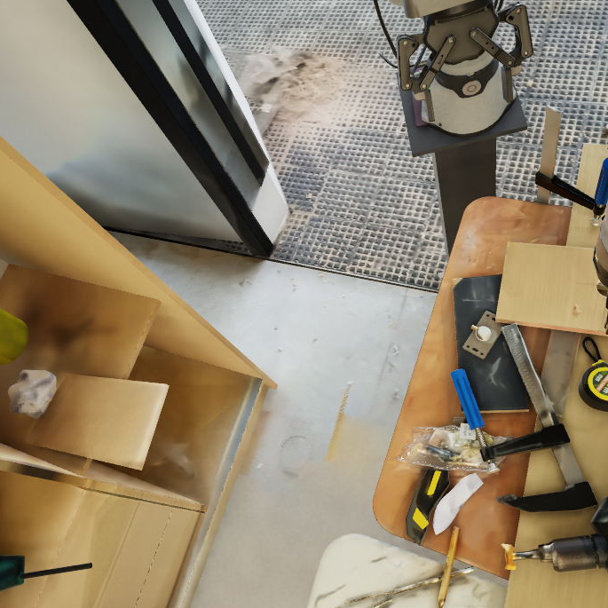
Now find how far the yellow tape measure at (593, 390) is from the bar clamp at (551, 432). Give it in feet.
0.3 ft
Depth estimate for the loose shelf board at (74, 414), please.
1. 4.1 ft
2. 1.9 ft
1
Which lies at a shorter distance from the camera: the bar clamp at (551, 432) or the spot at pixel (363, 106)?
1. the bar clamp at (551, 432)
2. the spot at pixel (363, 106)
1
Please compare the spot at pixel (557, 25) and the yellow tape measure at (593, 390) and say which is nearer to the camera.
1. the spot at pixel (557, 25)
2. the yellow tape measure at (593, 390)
2
